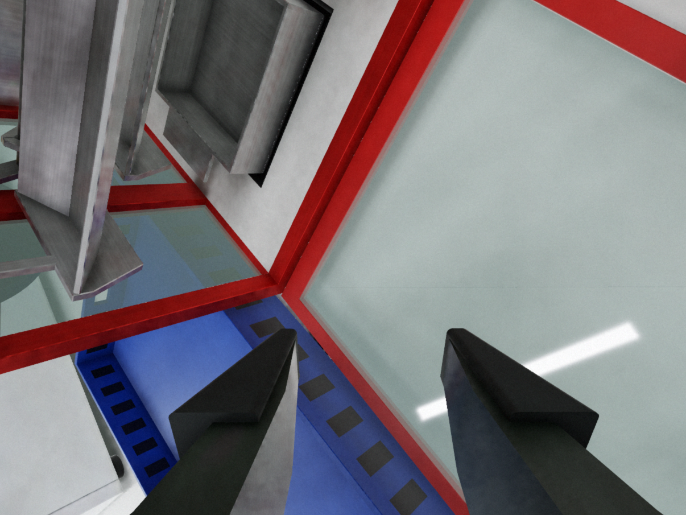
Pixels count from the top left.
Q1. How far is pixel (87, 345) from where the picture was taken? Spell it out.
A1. Fifteen centimetres.

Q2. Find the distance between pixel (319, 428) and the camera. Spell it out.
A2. Nineteen centimetres.

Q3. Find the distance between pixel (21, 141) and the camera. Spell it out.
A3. Fifteen centimetres.

